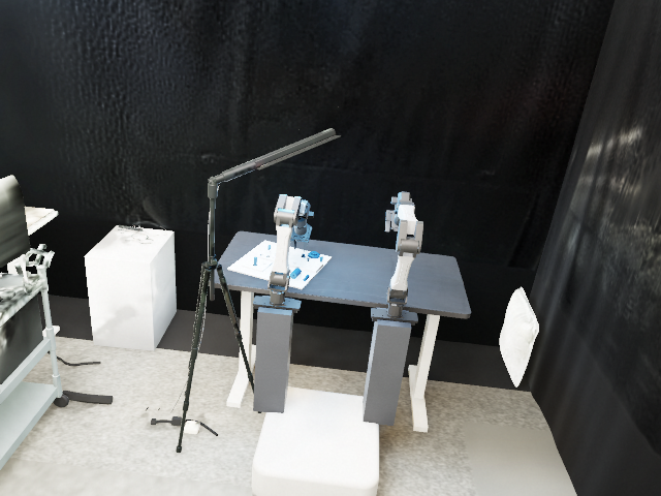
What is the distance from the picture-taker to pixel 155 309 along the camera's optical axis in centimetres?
309.7

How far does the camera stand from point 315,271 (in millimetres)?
2596

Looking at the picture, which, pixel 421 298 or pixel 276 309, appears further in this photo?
pixel 421 298

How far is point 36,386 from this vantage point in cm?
258.8

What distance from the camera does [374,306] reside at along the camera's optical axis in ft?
7.952

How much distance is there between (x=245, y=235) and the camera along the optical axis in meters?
2.954

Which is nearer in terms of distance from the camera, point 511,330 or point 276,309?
point 276,309

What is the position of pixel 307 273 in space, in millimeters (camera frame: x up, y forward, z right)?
(-121, 2597, -111)

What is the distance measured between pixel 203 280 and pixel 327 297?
0.543 metres

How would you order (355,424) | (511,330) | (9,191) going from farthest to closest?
(511,330), (355,424), (9,191)

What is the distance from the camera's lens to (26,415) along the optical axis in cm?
241.5

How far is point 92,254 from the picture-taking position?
2.940m

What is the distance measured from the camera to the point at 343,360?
3.251m

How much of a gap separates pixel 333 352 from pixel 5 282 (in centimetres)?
178.3

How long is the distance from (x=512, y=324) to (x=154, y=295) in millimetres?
2038

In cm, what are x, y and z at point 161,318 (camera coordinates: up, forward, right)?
(-42.0, 323.7, -100.3)

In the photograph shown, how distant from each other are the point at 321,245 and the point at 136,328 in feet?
3.815
